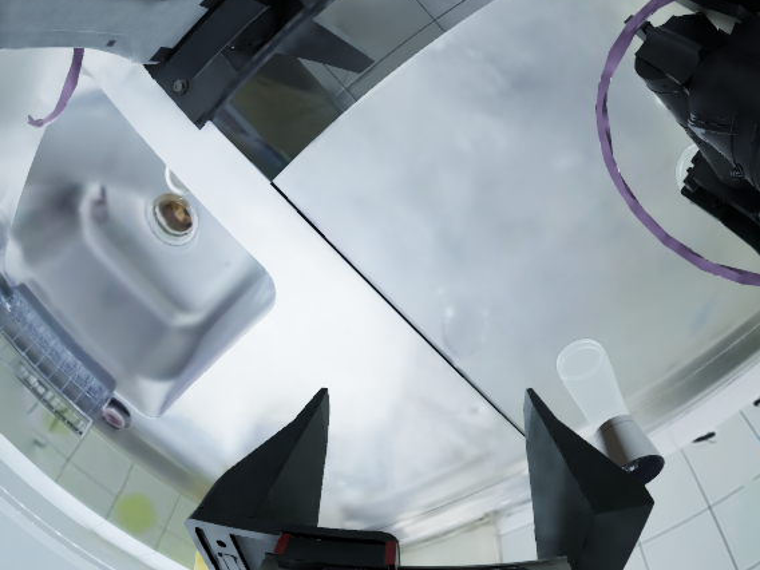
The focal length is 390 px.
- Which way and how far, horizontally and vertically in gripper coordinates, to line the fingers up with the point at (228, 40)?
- left: 11.9 centimeters; up: 19.6 centimeters
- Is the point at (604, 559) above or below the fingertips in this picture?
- below
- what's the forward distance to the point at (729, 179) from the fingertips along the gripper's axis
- 6.4 centimeters
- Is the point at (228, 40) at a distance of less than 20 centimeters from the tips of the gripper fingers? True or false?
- false
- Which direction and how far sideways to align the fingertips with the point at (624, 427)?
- right: 18.4 centimeters
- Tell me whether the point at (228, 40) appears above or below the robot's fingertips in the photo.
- above
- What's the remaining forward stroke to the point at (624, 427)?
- 12.9 centimeters
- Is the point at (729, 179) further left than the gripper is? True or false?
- false
